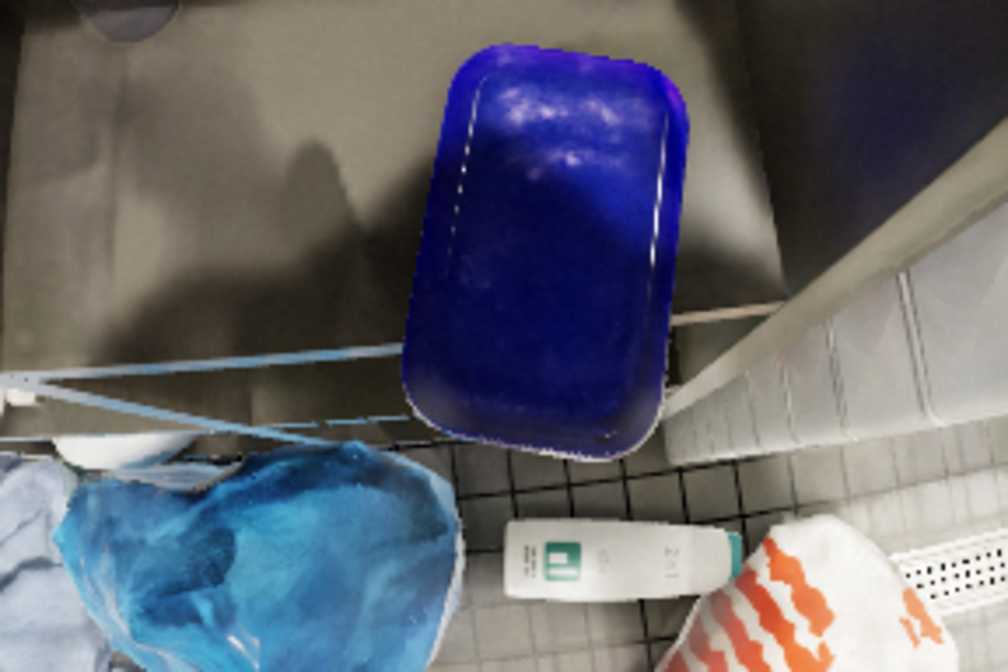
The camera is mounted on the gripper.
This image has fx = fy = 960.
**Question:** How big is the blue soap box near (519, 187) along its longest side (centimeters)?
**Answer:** 10.0 cm.

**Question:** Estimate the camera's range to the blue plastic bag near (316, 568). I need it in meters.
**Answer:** 0.618 m.

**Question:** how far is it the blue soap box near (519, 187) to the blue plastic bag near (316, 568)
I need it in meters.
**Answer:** 0.499 m.

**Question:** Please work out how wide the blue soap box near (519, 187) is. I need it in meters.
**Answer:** 0.063 m.

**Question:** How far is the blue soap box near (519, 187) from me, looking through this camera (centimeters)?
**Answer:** 23.5 cm.

